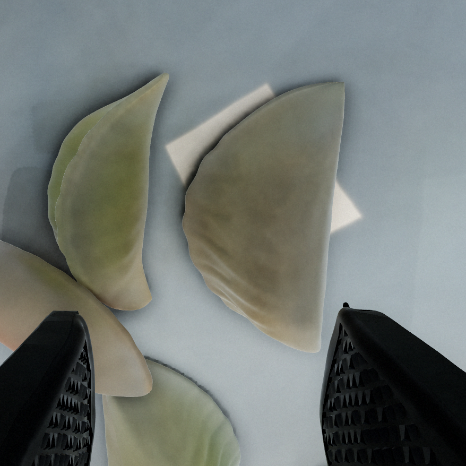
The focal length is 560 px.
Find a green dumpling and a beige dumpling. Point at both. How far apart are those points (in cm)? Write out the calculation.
Green dumpling: at (96, 201), depth ≈ 10.1 cm
Beige dumpling: at (287, 207), depth ≈ 9.6 cm
Gap in the image plane ≈ 3.3 cm
Depth gap = 10.1 − 9.6 = 0.5 cm
Total distance = √(gap in the image plane² + depth gap²) = √(3.3² + 0.5²) = 3.3 cm
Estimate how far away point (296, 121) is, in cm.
10.4
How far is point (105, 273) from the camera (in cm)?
11.0
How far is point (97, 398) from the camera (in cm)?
14.5
